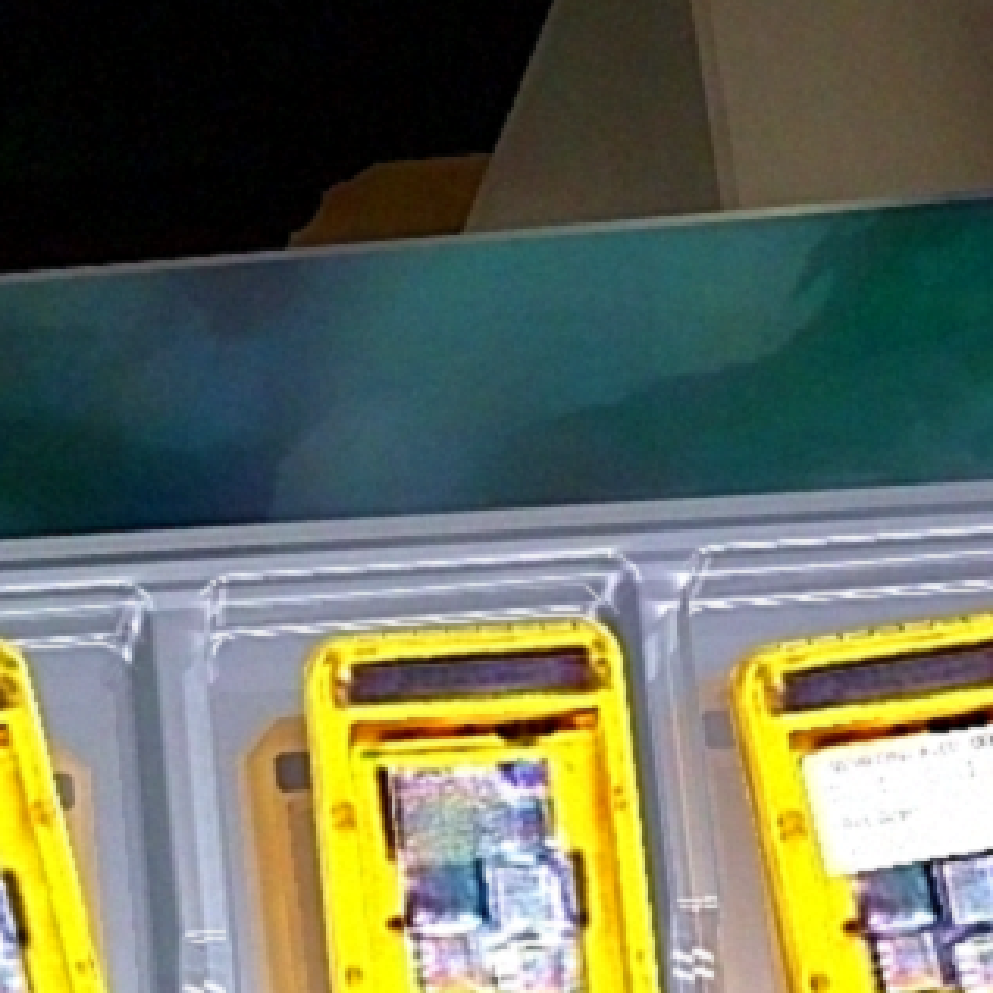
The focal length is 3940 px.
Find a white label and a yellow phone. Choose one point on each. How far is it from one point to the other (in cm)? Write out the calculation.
White label: at (897, 787), depth: about 76.7 cm
Yellow phone: at (480, 794), depth: about 76.4 cm
Difference across the image: about 8.1 cm
Depth difference = 76.7 - 76.4 = 0.3 cm
Straight-line distance = sqrt(difference across the image^2 + depth difference^2) = sqrt(8.1^2 + 0.3^2) = 8.1 cm
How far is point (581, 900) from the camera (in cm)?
76.1
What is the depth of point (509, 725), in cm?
76.8
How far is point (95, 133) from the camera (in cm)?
137.1
